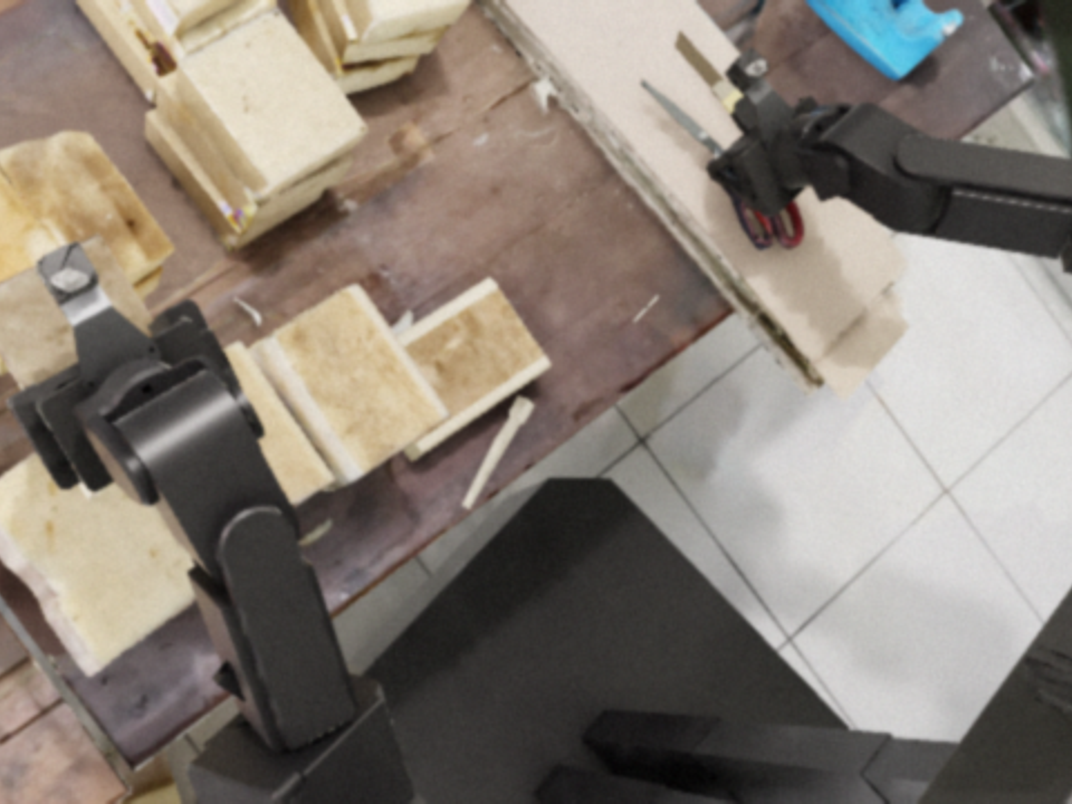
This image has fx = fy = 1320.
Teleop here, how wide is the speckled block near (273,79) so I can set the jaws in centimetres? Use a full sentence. The speckled block near (273,79) is roughly 10.8 centimeters across.
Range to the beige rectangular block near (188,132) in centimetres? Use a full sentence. The distance from the camera to the beige rectangular block near (188,132) is 111.6 centimeters.
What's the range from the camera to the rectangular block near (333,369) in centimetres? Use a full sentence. The camera is separated from the rectangular block near (333,369) by 99.2 centimeters.
